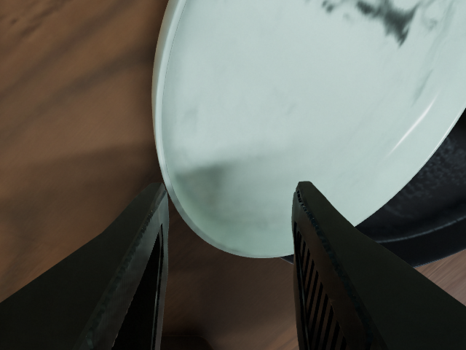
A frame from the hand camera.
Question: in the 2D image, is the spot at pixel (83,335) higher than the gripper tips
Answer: No.

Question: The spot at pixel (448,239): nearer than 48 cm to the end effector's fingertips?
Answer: Yes.

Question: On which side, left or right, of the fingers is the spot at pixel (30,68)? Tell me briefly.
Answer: Left, I think.

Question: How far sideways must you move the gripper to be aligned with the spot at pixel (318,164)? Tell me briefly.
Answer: From here, 4.3 cm to the right.

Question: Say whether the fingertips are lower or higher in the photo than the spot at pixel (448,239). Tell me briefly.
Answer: The fingertips are higher in the photo.

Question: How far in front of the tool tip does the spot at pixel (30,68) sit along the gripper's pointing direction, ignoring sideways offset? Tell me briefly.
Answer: About 6.0 cm.

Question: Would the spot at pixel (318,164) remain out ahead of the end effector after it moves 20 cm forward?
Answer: No.

